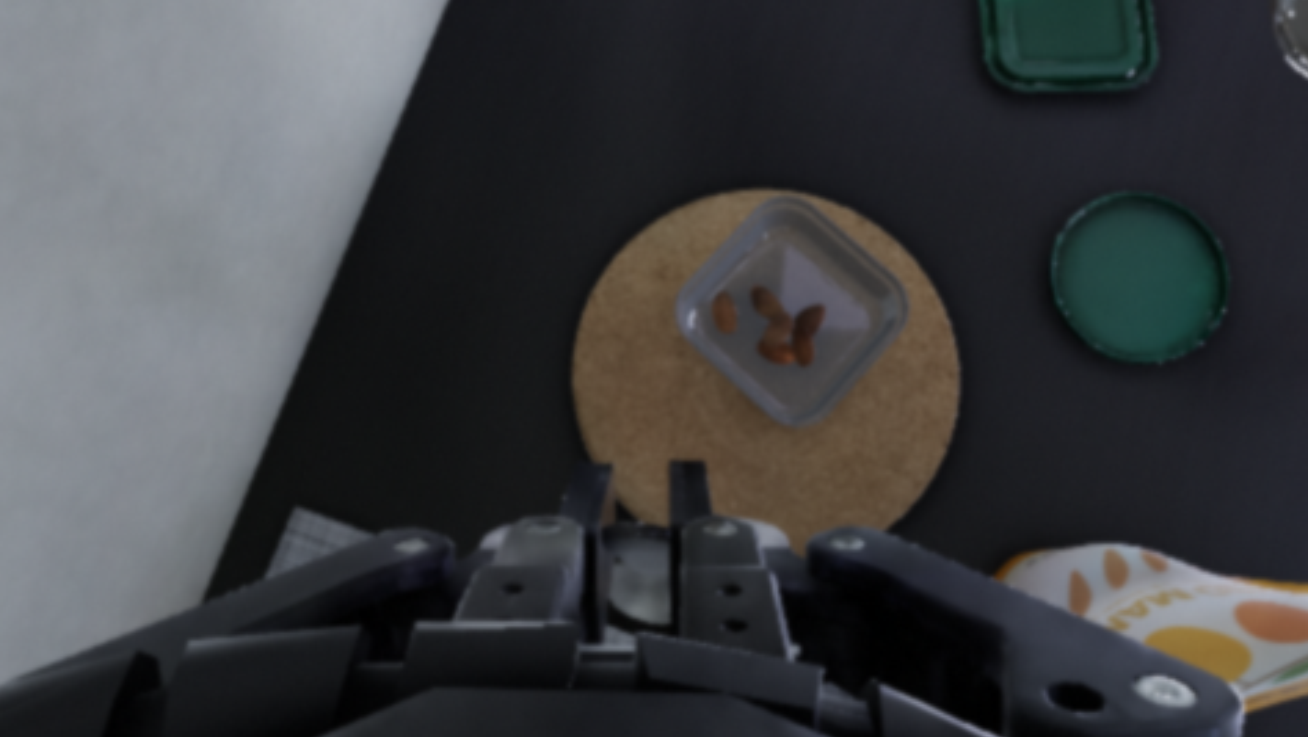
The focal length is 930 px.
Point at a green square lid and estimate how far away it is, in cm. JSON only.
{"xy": [1041, 28], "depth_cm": 48.5}
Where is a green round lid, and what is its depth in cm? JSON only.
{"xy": [1124, 277], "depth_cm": 46.0}
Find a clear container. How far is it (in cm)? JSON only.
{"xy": [820, 269], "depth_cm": 45.2}
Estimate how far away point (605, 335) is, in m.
0.447
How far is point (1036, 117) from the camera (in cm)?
48.0
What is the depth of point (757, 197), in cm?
46.1
